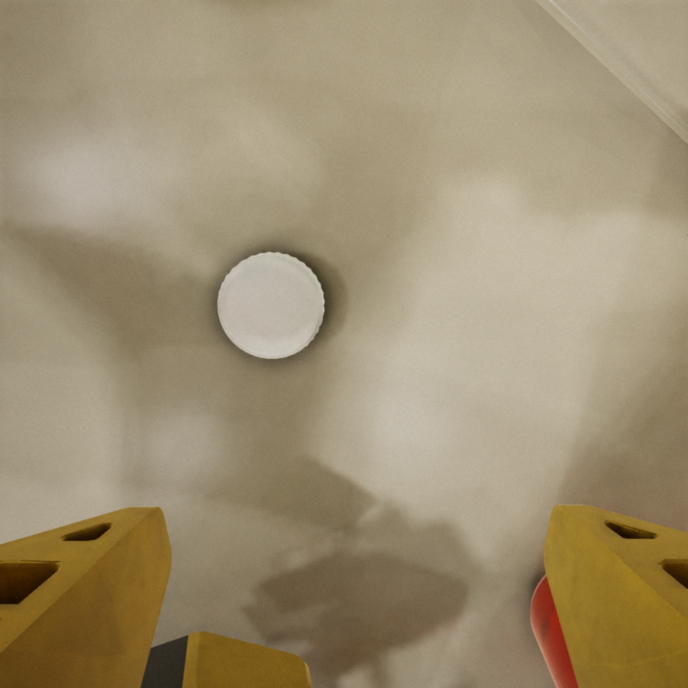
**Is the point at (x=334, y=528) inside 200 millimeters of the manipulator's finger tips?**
yes

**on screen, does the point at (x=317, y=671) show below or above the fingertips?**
In the photo, the point at (x=317, y=671) is below the fingertips.

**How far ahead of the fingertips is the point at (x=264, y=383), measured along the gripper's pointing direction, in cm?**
10.5 centimeters.

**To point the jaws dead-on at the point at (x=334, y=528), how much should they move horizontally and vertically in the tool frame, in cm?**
Move the gripper 0.7 centimeters to the left and 9.3 centimeters down.

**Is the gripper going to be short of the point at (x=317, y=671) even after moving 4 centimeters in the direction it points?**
yes

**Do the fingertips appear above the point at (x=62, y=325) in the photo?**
No.

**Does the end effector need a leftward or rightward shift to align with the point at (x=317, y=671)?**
Left, I think.

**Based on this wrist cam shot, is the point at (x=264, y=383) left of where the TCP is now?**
yes

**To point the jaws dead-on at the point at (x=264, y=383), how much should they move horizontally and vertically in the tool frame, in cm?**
The alignment correction needed for the point at (x=264, y=383) in gripper coordinates is 3.3 centimeters to the left and 3.2 centimeters down.

